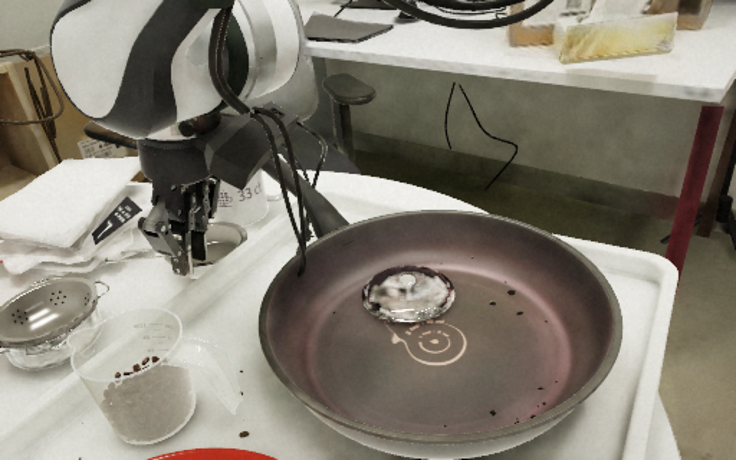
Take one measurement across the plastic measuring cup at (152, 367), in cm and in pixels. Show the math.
Real span ~ 10.8 cm
Edges: (131, 309), (176, 432)
Apparent span = sqrt((176 - 131)**2 + (432 - 309)**2) = 131 px
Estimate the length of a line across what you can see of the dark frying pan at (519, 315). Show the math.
Real span ~ 30.3 cm
Edges: (263, 296), (610, 370)
Apparent span = sqrt((610 - 263)**2 + (370 - 296)**2) = 355 px
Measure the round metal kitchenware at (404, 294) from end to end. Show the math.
Real span ~ 9.5 cm
Edges: (362, 294), (453, 294)
Apparent span = 453 - 362 = 91 px
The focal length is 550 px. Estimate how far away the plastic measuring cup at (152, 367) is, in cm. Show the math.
Depth = focal length * real span / apparent span = 550 * 10.8 / 131 = 45.3 cm
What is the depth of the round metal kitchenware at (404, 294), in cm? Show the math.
Depth = focal length * real span / apparent span = 550 * 9.5 / 91 = 57.4 cm
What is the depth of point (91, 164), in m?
0.769
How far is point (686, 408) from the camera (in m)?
1.293
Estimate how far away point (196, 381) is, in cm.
50.4
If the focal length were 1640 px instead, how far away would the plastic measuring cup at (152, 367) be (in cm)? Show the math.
Depth = focal length * real span / apparent span = 1640 * 10.8 / 131 = 135.2 cm
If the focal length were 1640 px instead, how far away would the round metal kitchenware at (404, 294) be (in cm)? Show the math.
Depth = focal length * real span / apparent span = 1640 * 9.5 / 91 = 171.2 cm
